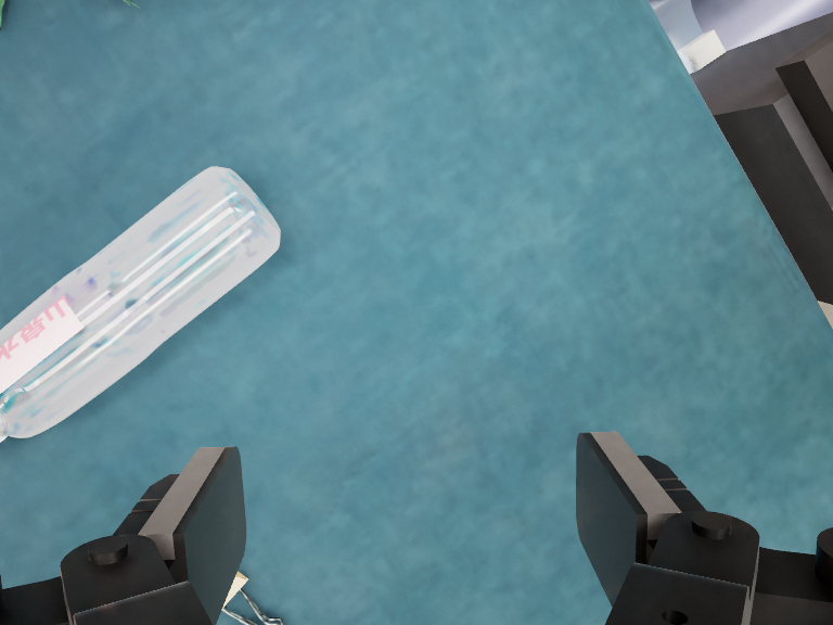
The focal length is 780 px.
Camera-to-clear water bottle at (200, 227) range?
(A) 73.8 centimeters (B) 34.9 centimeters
(B) 34.9 centimeters
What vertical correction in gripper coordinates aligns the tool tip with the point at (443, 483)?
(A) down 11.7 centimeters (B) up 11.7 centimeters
(A) down 11.7 centimeters
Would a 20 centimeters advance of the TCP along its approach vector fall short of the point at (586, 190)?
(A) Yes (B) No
(A) Yes
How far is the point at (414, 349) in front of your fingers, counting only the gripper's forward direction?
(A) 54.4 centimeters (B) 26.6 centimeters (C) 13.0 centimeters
(B) 26.6 centimeters
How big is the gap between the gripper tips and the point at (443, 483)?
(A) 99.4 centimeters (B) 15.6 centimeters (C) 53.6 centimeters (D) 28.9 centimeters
(D) 28.9 centimeters
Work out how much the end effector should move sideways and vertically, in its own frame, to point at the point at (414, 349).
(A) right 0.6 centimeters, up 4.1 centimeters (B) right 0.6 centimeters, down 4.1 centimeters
(B) right 0.6 centimeters, down 4.1 centimeters
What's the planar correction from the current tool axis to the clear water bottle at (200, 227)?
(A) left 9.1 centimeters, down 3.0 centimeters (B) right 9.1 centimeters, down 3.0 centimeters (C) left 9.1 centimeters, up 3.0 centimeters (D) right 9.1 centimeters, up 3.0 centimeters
(C) left 9.1 centimeters, up 3.0 centimeters
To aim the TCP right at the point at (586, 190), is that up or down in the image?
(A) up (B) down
(A) up
